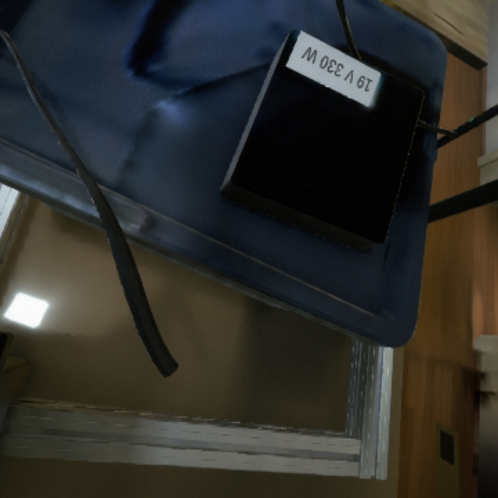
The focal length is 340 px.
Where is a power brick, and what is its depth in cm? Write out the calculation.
Pixel: (323, 152)
Edges: (298, 226), (365, 63)
Apparent size = sqrt((365 - 298)^2 + (226 - 63)^2) = 176 px
Real size ≈ 13.5 cm
Distance from the camera = focal length * real size / apparent size = 340 * 13.5 / 176 = 26.1 cm
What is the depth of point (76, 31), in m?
0.236
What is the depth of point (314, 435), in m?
0.391
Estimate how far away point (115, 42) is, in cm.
24.4
